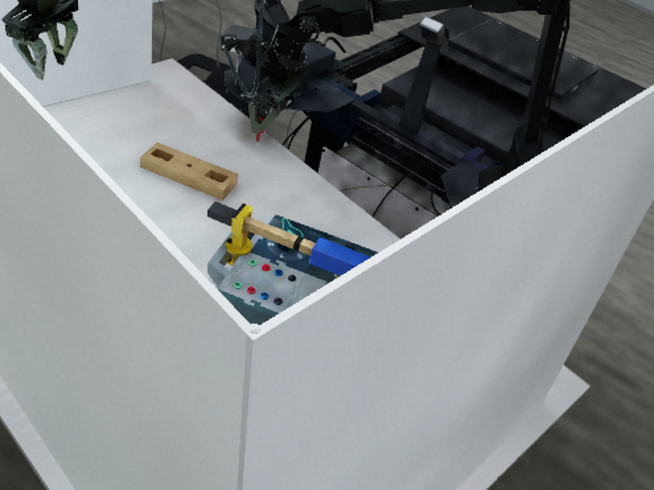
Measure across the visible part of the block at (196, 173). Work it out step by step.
Physical size ≈ 19.5 cm
Opposite edges: (145, 153), (233, 188)
Size in the image = √((233 − 145)² + (188 − 153)²) = 95 px
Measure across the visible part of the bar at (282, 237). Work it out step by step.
Physical size ≈ 11.8 cm
Opposite edges: (243, 221), (311, 249)
Size in the image = √((311 − 243)² + (249 − 221)²) = 74 px
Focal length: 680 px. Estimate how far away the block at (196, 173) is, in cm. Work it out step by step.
Depth = focal length × physical size / size in the image = 680 × 19.5 / 95 = 139.6 cm
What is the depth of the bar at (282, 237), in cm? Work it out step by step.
Depth = focal length × physical size / size in the image = 680 × 11.8 / 74 = 108.4 cm
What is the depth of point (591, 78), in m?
1.695
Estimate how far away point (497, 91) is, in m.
1.716
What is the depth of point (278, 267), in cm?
110.2
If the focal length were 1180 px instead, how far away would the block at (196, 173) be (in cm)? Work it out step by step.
Depth = focal length × physical size / size in the image = 1180 × 19.5 / 95 = 242.2 cm
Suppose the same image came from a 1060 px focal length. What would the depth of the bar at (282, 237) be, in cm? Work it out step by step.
Depth = focal length × physical size / size in the image = 1060 × 11.8 / 74 = 169.0 cm
